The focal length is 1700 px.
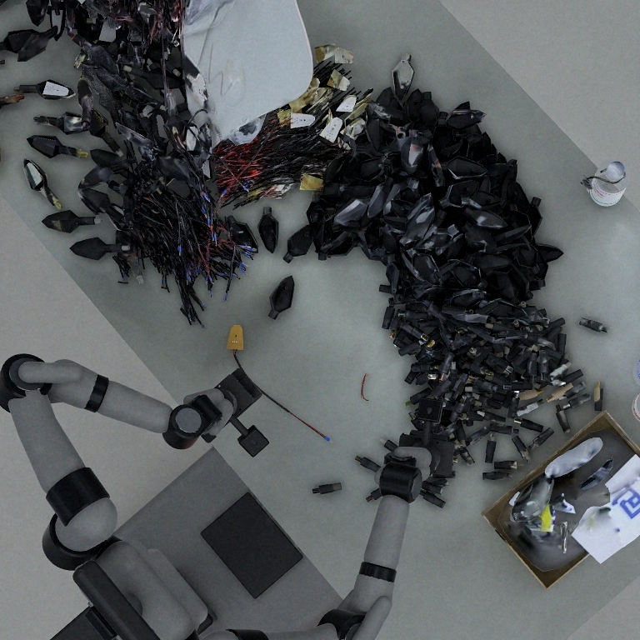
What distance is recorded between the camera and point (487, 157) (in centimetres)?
330.3

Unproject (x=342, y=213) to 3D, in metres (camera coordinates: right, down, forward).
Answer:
(0.044, -0.206, 3.290)

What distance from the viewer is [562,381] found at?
3285mm

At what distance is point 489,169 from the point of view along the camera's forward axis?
3287 millimetres

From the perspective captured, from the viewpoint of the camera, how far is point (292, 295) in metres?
3.353

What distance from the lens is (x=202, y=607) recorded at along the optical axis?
10.287ft

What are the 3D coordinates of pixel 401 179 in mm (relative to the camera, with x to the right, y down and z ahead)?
(156, -270, 3270)

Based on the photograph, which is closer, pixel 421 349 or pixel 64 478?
pixel 64 478

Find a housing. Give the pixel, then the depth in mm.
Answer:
(406, 68), 3382 mm

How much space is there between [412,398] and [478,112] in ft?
1.862

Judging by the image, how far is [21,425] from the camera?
9.177ft

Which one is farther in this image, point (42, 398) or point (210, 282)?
point (210, 282)

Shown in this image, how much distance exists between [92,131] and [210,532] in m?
1.050

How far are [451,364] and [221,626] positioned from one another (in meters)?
1.026

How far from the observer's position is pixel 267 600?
3922 millimetres

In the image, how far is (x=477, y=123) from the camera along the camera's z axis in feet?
10.684

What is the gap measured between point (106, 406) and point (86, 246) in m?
0.598

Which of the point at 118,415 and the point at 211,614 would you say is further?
the point at 211,614
